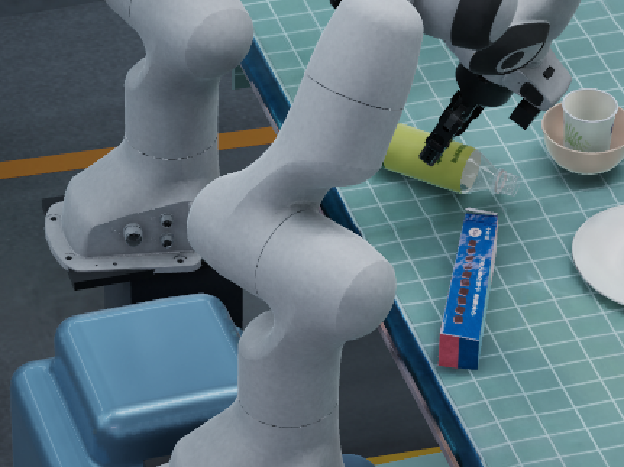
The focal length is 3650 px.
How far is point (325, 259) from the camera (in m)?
3.791
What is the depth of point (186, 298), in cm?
429.7
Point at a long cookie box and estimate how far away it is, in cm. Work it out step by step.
Location: (472, 288)
Edge pixels: (450, 286), (489, 292)
Apparent size = √((489 − 450)² + (292 − 286)²) = 39 px
Physical size ≈ 4.6 cm
Distance from the camera = focal length × physical size / apparent size = 3650 × 4.6 / 39 = 430.5 cm
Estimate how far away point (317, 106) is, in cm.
378.1
